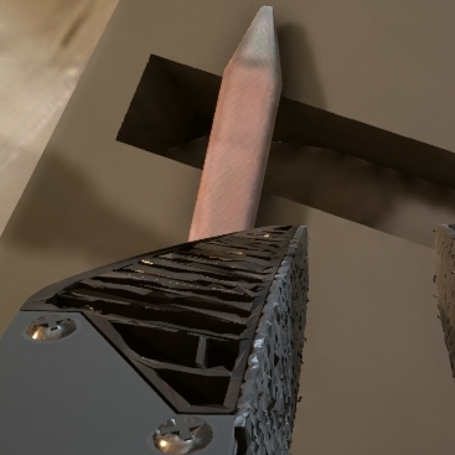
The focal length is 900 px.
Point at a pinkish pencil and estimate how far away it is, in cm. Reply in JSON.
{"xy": [243, 159], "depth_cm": 24.6}
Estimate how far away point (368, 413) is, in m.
0.24
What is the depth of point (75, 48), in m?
0.34
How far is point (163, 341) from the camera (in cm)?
8.9
